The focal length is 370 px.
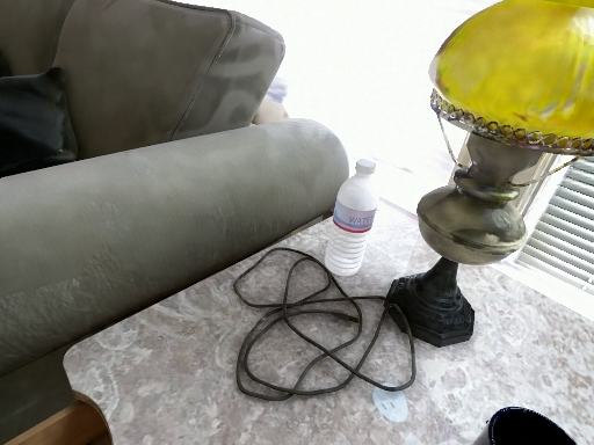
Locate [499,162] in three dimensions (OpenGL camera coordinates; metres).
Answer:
(0.218, 0.064, -0.396)

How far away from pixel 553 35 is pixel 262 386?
449 mm

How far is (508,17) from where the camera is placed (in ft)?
1.061

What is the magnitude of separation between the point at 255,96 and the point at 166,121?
0.174 metres

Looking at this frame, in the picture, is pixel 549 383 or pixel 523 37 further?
pixel 549 383

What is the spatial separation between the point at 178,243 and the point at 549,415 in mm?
524

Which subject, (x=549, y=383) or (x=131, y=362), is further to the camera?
(x=549, y=383)

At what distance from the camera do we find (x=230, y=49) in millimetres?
586

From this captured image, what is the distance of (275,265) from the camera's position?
0.619m

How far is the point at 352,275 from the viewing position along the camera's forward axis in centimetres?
62.2

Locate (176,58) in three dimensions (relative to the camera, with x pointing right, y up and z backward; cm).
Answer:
(-19.8, 27.1, -60.7)

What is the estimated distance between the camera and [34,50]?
3.199ft

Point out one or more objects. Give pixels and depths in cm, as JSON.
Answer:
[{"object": "plastic water bottle", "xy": [350, 238], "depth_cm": 56.9}, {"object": "dark cable", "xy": [347, 315], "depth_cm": 52.7}, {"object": "yellow lamp", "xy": [477, 236], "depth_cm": 42.1}]

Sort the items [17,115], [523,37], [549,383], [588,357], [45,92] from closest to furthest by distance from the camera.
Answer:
[523,37], [549,383], [588,357], [17,115], [45,92]

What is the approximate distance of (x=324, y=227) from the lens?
731mm

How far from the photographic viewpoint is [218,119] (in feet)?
2.263

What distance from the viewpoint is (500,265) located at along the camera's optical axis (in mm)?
767

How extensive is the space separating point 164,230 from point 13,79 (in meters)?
0.509
